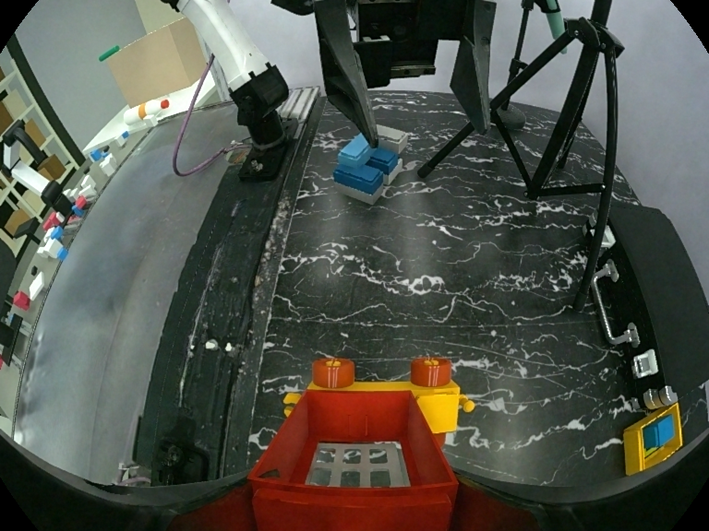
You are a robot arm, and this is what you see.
the black music stand located at (579, 99) ahead of fingertips along the approach axis: 177mm
the black case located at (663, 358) ahead of fingertips along the approach axis: 75mm
gripper lateral delta to the black music stand located at (579, 99): right: 251mm
L/R of the black case w.r.t. gripper: right
